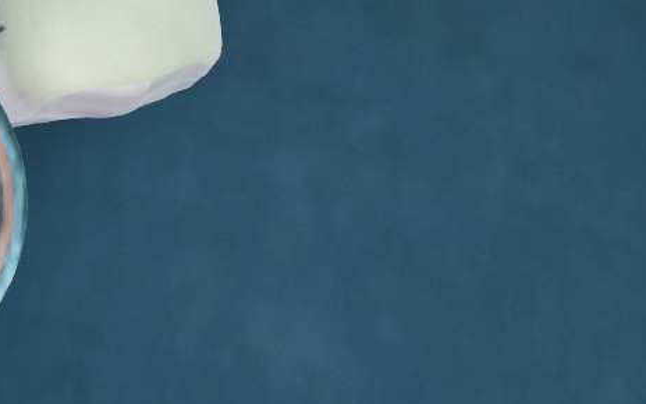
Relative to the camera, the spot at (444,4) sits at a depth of 0.607 m.
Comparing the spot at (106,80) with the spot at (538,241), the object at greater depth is the spot at (538,241).
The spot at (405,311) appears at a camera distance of 0.599 m.
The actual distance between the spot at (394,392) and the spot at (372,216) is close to 0.044 m.
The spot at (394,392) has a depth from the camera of 0.597 m.
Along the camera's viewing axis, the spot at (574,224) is 0.628 m out.
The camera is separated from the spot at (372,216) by 0.594 m.
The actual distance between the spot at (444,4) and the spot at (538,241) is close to 0.066 m.
